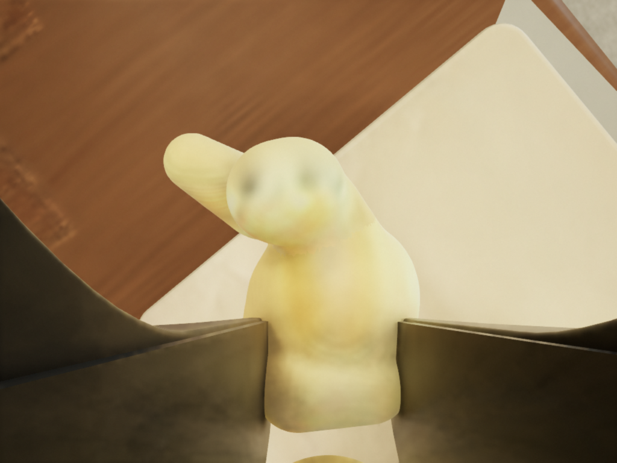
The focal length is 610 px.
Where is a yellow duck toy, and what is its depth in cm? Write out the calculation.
Location: (305, 275)
Opposite edges: (259, 144), (373, 424)
Apparent size = sqrt((373 - 259)^2 + (424 - 144)^2) = 302 px
True size ≈ 4.5 cm
Distance = focal length * true size / apparent size = 610 * 4.5 / 302 = 9.1 cm
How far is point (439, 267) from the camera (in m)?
0.182
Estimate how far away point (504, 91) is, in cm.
18.3
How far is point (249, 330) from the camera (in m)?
0.071
